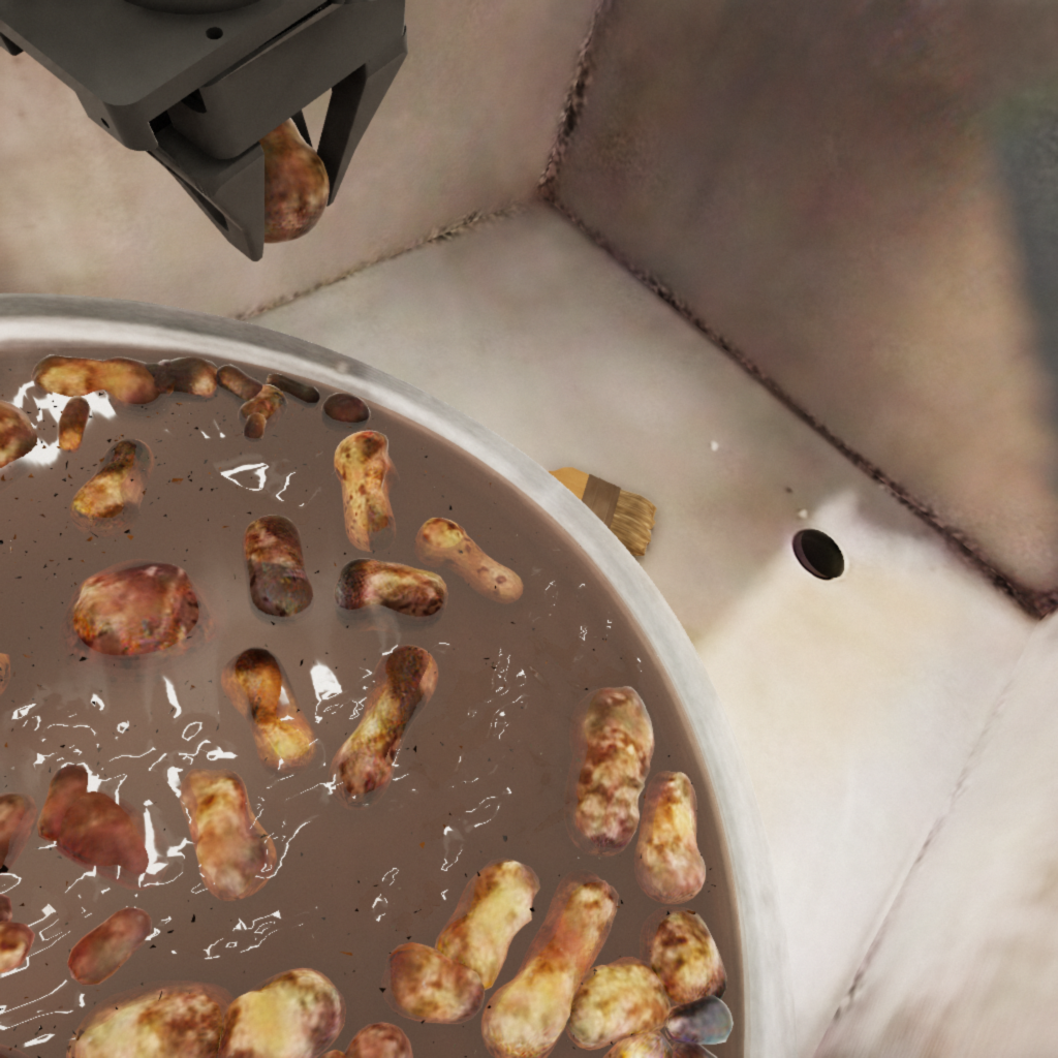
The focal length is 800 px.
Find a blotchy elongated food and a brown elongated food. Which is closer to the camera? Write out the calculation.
Blotchy elongated food: pixel (239, 859), depth ≈ 29.0 cm
Brown elongated food: pixel (359, 475), depth ≈ 39.8 cm
Compare the depths: 29.0 < 39.8
Answer: blotchy elongated food
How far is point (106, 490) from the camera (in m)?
0.36
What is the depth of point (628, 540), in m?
0.59
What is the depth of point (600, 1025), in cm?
28.9
